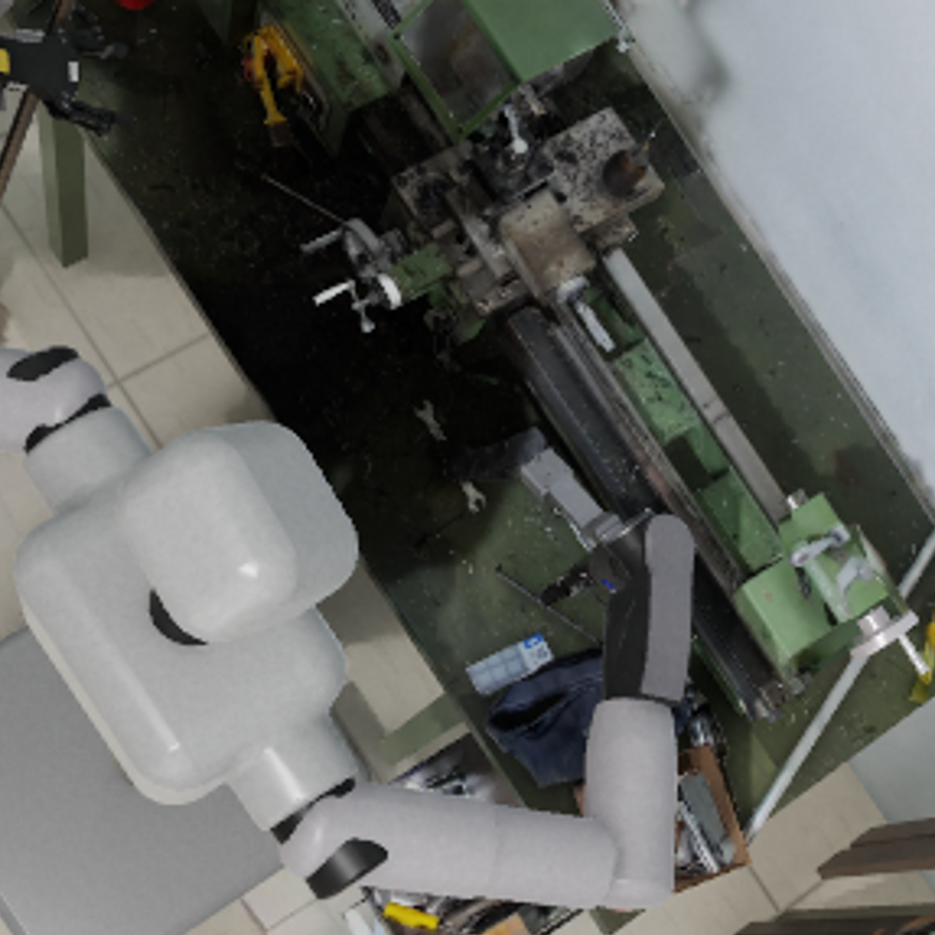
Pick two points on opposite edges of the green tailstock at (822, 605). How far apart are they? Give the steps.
Physical size ≈ 15.7 cm
Edges: (765, 644), (885, 564)
Size in pixels = √((885 − 765)² + (644 − 564)²) = 144 px
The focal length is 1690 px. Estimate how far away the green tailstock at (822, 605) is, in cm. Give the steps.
Depth = focal length × physical size ÷ size in pixels = 1690 × 15.7 ÷ 144 = 184.3 cm
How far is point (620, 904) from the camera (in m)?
1.583
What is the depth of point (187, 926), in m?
2.314
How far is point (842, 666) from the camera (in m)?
2.085
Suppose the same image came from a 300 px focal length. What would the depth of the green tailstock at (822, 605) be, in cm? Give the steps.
Depth = focal length × physical size ÷ size in pixels = 300 × 15.7 ÷ 144 = 32.7 cm
